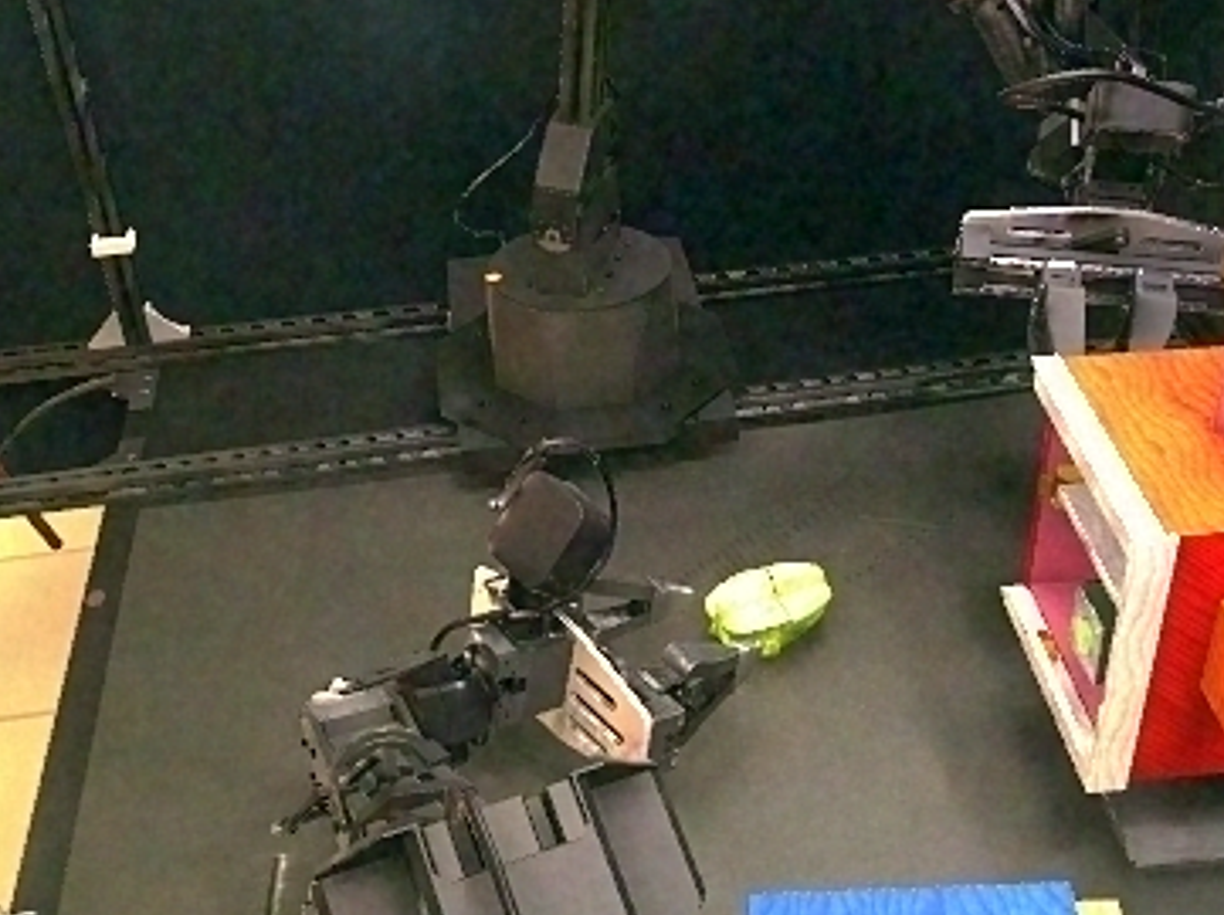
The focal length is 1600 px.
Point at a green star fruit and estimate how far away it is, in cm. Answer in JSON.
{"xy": [751, 608], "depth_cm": 89.2}
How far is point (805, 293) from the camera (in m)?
1.243
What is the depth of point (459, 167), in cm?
121.4
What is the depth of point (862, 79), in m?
1.168
